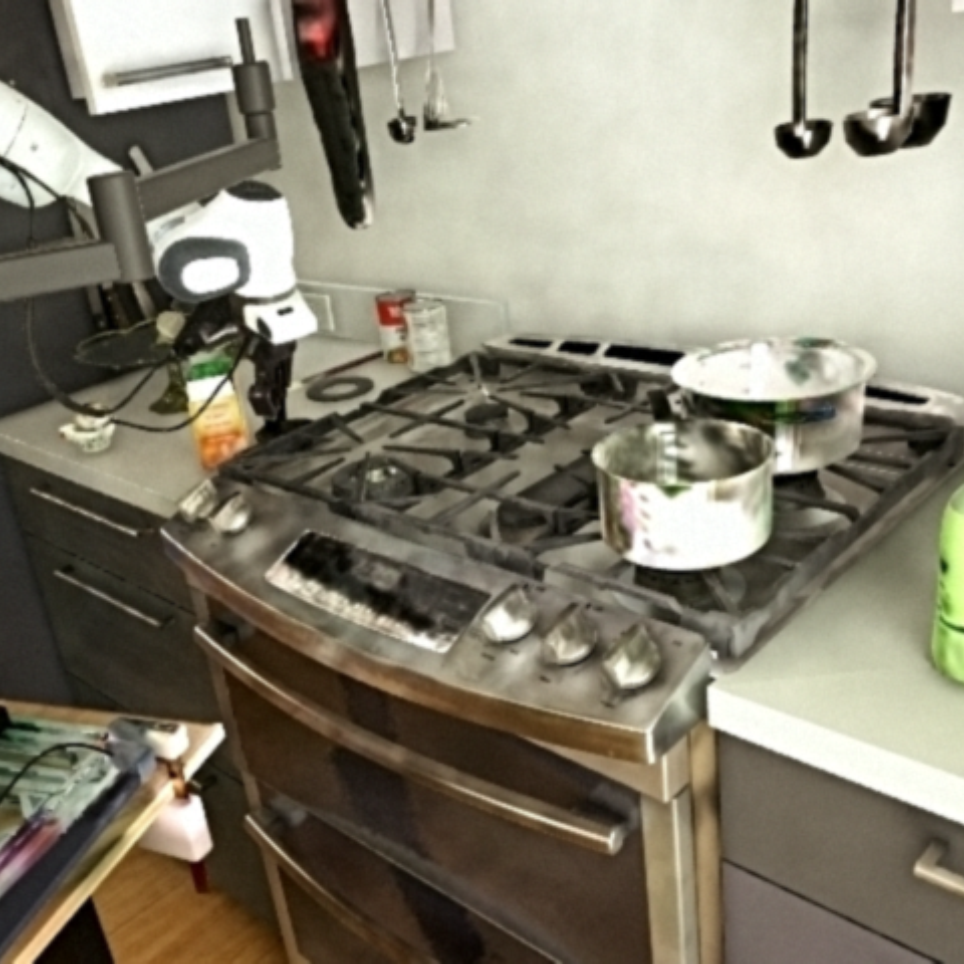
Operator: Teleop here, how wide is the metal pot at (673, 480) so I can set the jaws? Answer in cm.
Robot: 16.3 centimeters
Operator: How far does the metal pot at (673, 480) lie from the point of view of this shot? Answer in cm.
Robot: 118.0 centimeters
